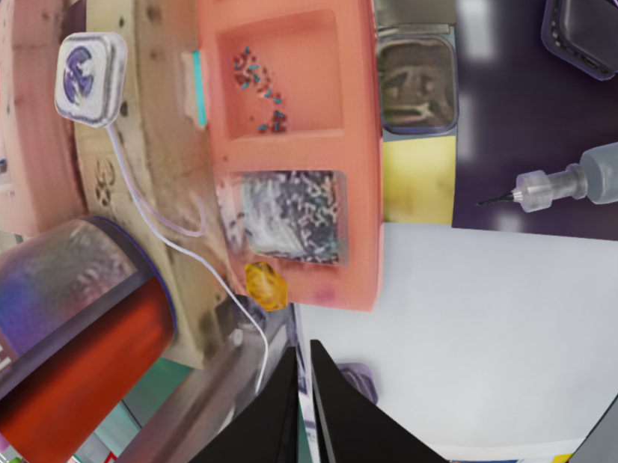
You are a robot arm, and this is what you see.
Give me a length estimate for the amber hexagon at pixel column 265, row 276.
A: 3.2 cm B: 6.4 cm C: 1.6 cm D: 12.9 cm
A
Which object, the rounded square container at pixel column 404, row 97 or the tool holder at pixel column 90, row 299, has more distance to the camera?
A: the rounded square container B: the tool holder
A
